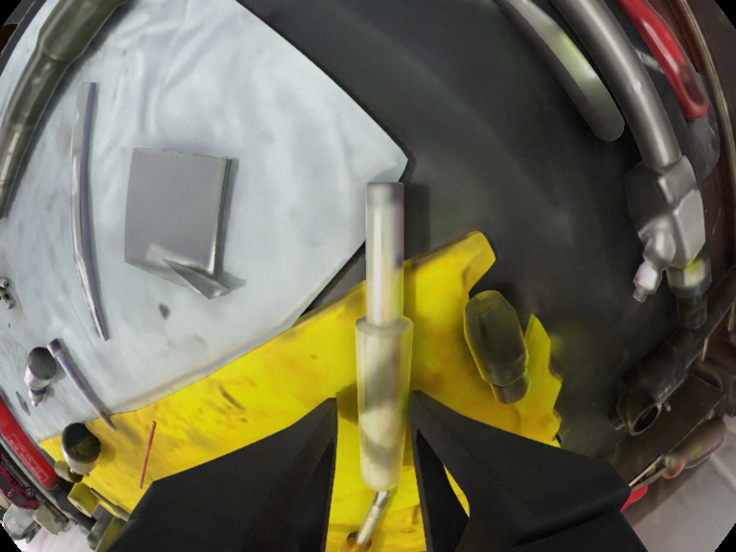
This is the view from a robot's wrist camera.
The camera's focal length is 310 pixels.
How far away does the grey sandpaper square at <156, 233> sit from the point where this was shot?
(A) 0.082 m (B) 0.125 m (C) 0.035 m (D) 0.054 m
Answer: A
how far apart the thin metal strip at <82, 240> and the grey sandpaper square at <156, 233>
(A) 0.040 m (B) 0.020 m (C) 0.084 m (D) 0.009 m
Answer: A
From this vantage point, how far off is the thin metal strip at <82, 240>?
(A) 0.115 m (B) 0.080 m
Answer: B
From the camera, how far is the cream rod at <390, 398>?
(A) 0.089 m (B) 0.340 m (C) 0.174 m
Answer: A
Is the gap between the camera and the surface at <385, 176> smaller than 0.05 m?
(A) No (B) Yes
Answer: A
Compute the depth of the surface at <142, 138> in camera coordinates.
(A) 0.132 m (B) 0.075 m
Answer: B
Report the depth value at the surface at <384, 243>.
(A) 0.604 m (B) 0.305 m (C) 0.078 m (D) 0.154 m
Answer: C
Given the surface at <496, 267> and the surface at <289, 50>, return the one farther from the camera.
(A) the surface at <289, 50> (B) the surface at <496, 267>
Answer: B
